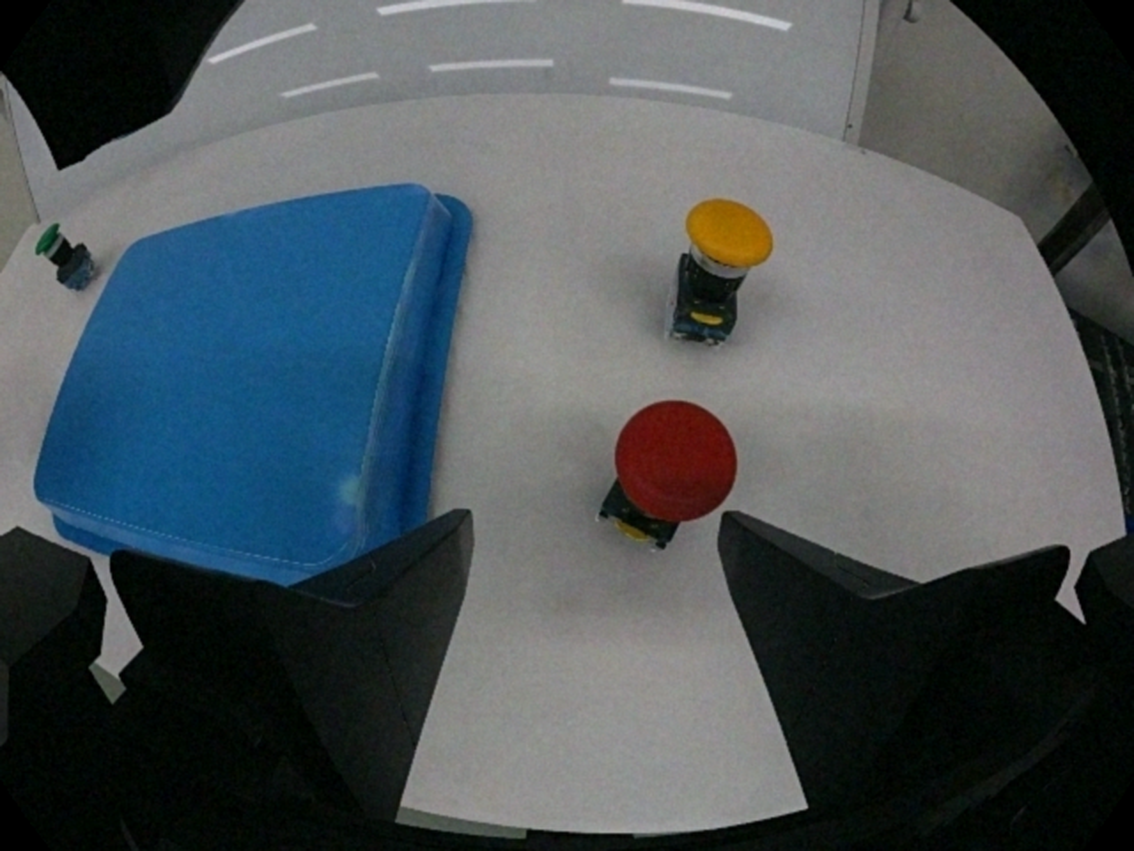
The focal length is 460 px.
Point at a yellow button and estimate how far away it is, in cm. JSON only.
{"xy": [691, 316], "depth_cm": 20.8}
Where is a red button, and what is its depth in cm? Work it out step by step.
Location: (684, 465)
Edge pixels: (616, 446), (721, 503)
Span in pixels = √((721 - 616)² + (503 - 446)²) = 119 px
True span ≈ 3.6 cm
Depth = focal length × true span / span in pixels = 460 × 3.6 / 119 = 13.9 cm
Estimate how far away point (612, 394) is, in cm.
23.1
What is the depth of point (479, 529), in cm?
20.6
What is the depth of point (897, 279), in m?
0.268
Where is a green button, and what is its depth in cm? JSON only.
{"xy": [69, 268], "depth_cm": 25.0}
